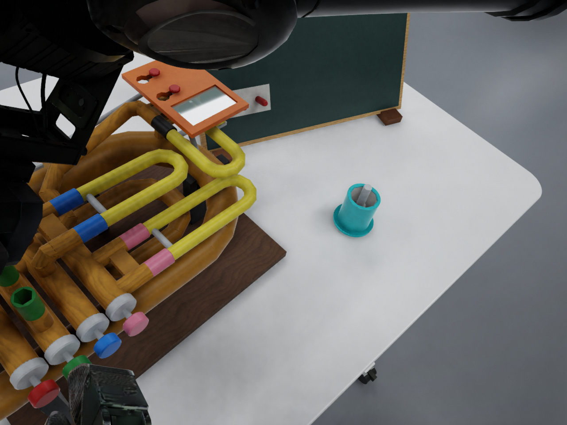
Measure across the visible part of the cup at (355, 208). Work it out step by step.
True size ≈ 4.1 cm
Endpoints: (342, 203), (372, 216)
Size in pixels = √((372 - 342)² + (216 - 203)²) = 33 px
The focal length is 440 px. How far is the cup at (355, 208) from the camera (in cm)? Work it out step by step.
Depth = focal length × true size / size in pixels = 440 × 4.1 / 33 = 54.7 cm
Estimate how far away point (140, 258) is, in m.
0.40
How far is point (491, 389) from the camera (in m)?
1.28
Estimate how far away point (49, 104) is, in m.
0.27
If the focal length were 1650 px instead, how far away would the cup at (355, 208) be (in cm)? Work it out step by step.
Depth = focal length × true size / size in pixels = 1650 × 4.1 / 33 = 205.0 cm
